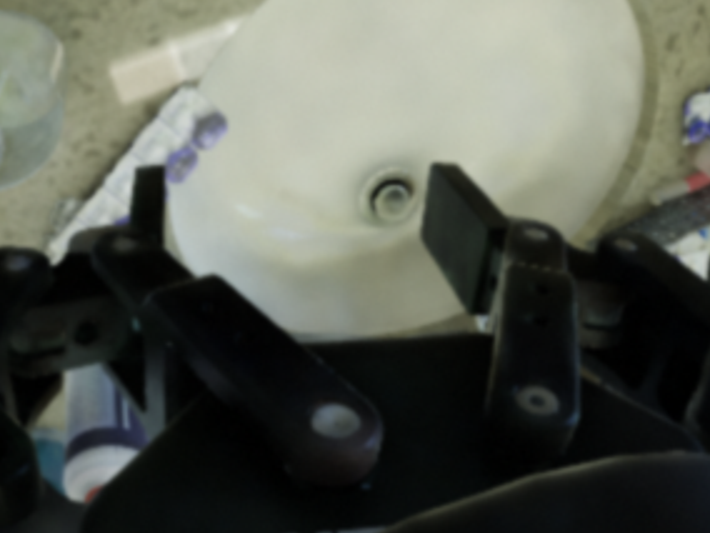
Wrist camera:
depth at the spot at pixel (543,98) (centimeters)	66.2
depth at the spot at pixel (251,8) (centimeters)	40.8
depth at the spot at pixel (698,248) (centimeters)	66.2
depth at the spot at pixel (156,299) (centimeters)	9.4
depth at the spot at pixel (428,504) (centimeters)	7.7
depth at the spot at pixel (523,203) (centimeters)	68.5
